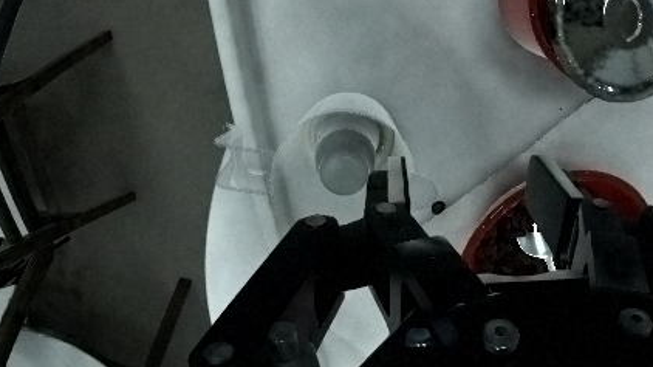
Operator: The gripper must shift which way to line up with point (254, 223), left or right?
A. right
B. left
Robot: B.
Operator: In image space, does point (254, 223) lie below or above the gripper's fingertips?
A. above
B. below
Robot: B.
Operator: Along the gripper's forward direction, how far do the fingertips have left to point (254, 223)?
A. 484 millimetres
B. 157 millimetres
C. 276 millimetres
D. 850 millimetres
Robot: B.
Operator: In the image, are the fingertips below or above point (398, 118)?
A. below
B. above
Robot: A.
